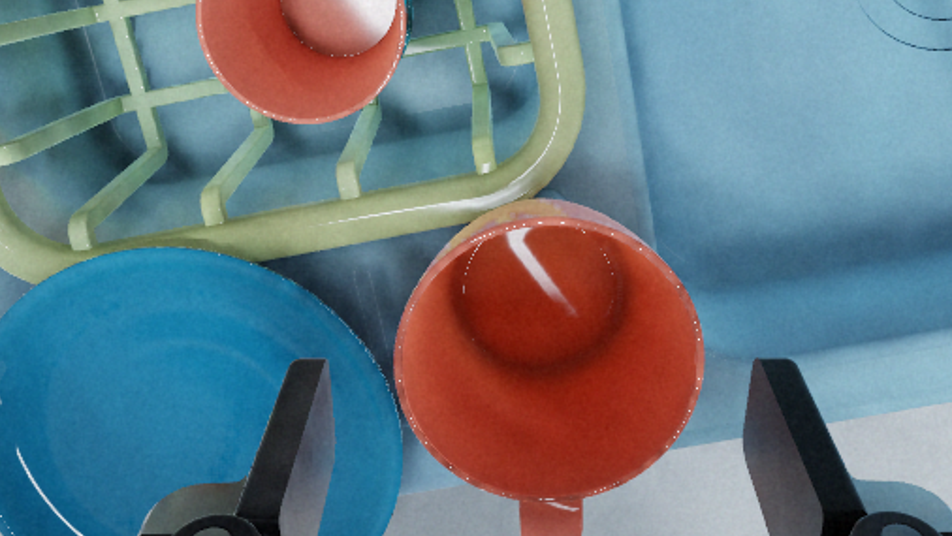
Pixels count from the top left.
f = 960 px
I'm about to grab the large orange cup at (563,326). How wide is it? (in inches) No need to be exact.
Just about 2 in.
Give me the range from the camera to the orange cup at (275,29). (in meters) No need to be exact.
0.23 m from the camera.
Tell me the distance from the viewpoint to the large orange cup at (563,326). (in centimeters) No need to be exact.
It's about 22 cm away.
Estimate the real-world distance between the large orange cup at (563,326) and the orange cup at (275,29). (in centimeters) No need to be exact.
Looks like 10 cm.
